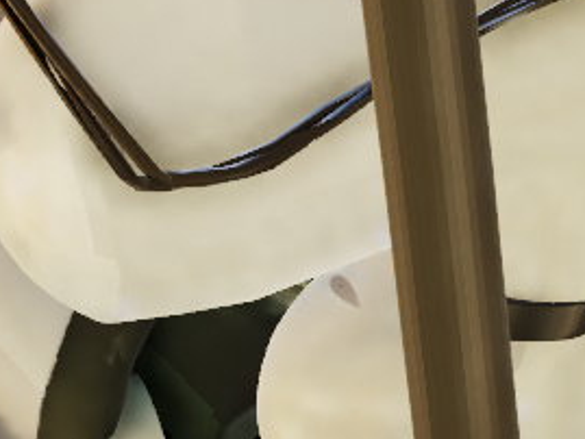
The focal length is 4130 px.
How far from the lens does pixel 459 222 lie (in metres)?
0.85

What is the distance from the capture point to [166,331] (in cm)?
148.6

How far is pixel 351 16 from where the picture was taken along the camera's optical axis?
3.854 ft

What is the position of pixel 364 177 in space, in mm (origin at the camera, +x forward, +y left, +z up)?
(1182, -21, 12)

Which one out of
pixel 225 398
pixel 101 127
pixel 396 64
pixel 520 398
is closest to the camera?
pixel 396 64

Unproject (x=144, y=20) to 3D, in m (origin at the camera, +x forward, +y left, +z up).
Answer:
(1.168, 0.042, 0.056)

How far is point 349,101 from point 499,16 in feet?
0.17

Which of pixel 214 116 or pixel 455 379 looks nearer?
pixel 455 379

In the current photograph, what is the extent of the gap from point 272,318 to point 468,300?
0.64 meters

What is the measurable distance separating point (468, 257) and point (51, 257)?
0.34 meters

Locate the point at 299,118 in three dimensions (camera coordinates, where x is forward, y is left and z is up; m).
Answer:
(1.168, -0.002, 0.029)

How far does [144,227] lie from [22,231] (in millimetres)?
39

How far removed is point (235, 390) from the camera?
1.48 meters

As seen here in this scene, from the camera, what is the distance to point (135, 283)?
117.7 cm

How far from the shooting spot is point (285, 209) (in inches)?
46.27

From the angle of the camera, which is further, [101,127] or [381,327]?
[381,327]

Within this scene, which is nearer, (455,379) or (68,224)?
(455,379)

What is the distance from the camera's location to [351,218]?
118.9cm

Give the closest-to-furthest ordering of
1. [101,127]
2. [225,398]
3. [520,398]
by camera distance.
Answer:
[101,127] → [520,398] → [225,398]

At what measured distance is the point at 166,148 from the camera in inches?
45.70

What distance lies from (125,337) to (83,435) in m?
0.04

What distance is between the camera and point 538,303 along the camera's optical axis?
48.80 inches

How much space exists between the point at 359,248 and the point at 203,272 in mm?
52
